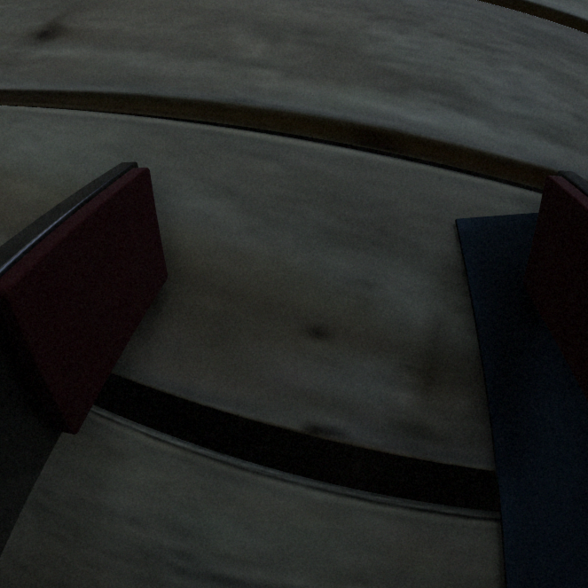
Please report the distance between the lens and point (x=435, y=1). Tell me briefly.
Looks like 10.9cm.
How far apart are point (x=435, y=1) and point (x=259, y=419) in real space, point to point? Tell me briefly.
It comes to 12.6cm.
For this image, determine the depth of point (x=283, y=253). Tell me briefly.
That's 9.0cm.
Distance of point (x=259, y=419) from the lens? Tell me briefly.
Roughly 8.1cm from the viewpoint.
